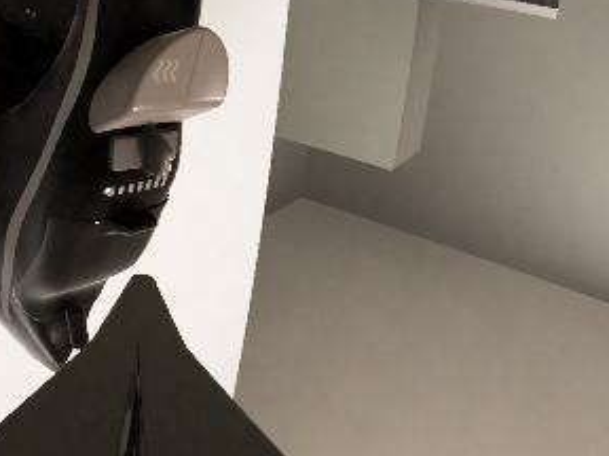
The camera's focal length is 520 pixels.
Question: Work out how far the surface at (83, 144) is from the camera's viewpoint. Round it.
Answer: 13 cm

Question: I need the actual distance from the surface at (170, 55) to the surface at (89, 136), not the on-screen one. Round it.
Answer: 3 cm

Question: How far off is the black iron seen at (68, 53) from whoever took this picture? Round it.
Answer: 12 cm

